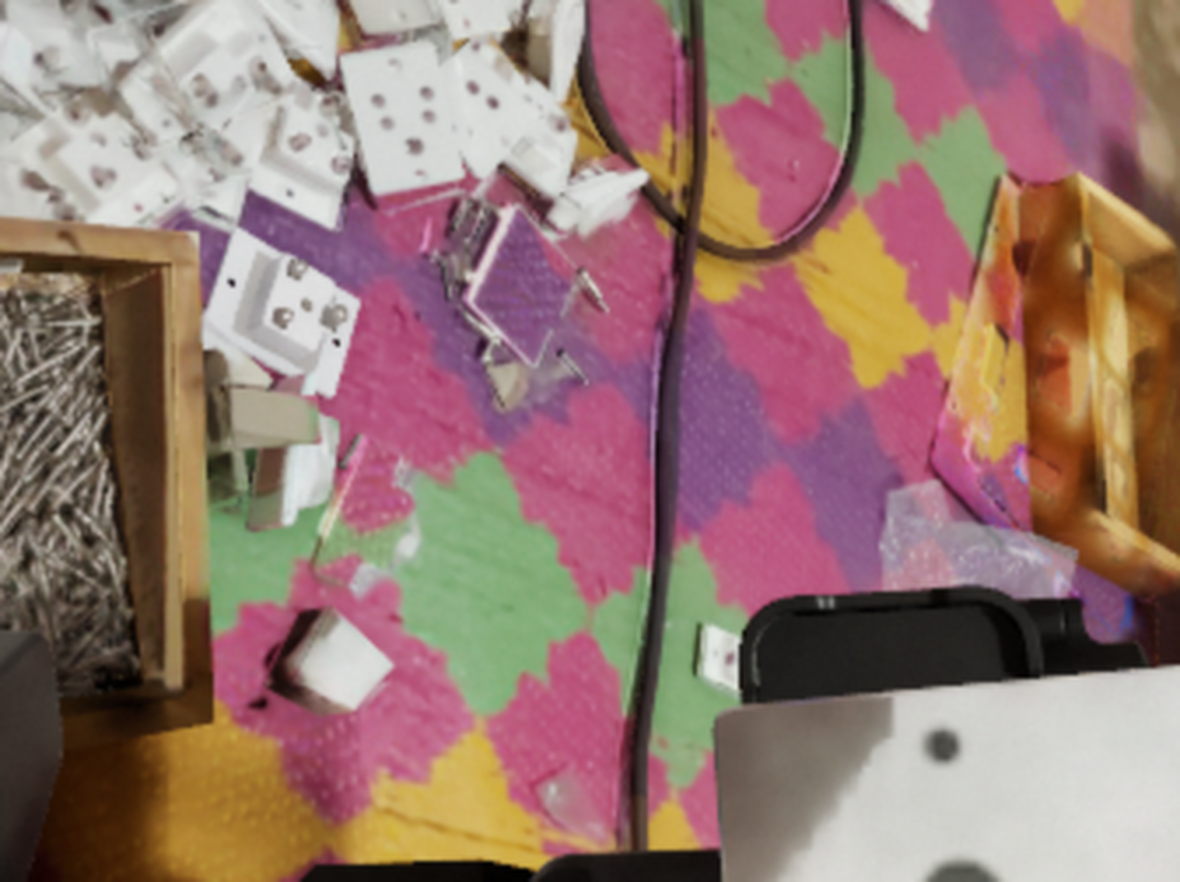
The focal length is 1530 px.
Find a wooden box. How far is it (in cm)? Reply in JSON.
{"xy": [1080, 351], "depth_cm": 90.7}
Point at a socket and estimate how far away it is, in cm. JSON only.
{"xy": [414, 124], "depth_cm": 59.2}
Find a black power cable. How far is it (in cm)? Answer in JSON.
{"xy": [660, 561], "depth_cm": 66.6}
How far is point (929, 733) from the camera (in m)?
0.13
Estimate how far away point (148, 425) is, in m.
0.46
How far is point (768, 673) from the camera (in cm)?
25.0
